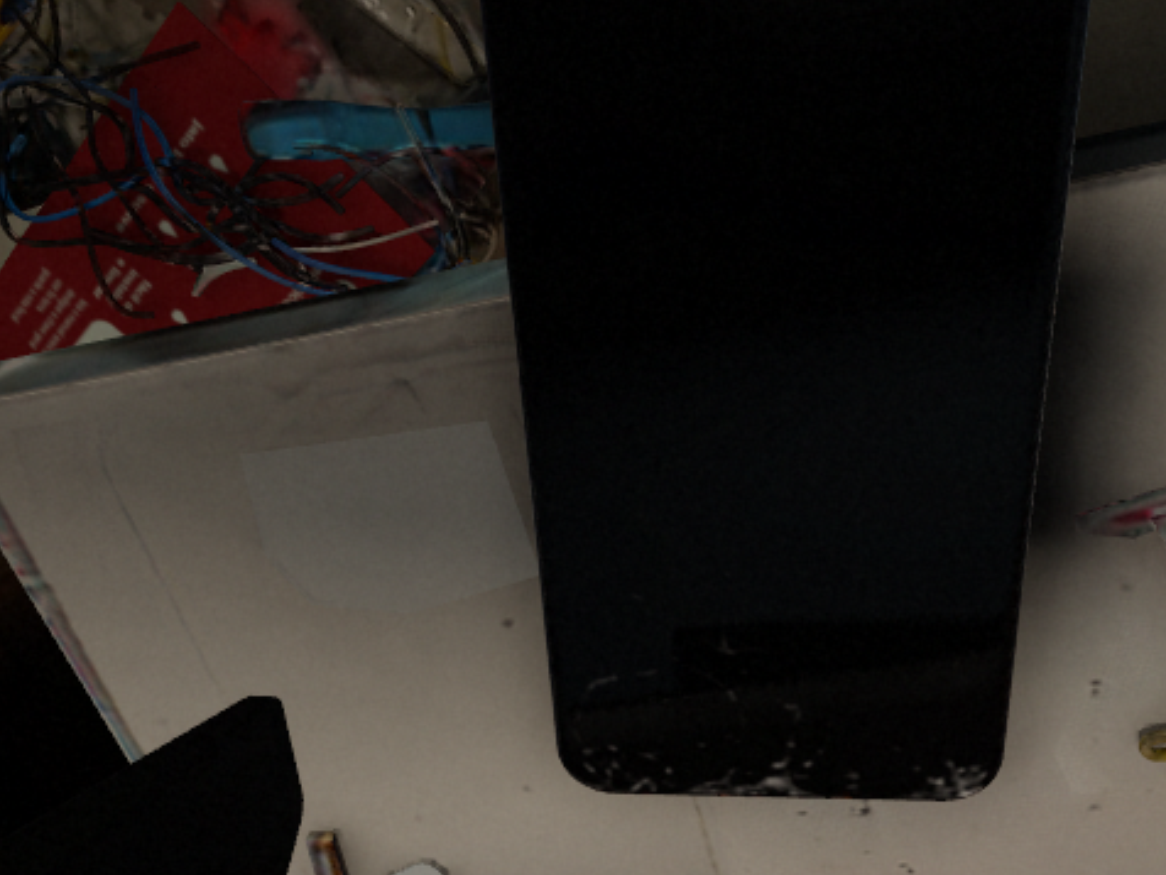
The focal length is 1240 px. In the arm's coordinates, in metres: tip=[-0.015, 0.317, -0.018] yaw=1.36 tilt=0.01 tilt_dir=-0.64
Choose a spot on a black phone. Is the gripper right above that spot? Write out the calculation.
Black phone: pixel (838, 459)
Where the gripper would land: (781, 391)
Error right in the picture ≈ 0.008 m
Error up in the picture ≈ -0.010 m
Picture right, in the arm's axes = (cos(yaw), sin(yaw)) = (cos(1.36), sin(1.36)) = (0.209, 0.978)
Picture up, in the arm's axes = (-sin(yaw), cos(yaw)) = (-0.978, 0.209)
Move = error right × picture right + error up × picture up = 0.008 × (0.209, 0.978) + (-0.010) × (-0.978, 0.209) = (0.011, 0.006) m
New position = tip + move = (-0.015, 0.317) + (0.011, 0.006) = (-0.004, 0.323) m
Distance to move = √(0.011² + 0.006²) = 0.013 m
Lined up (within 0.02 m)? 0.013 < 0.02, so yes
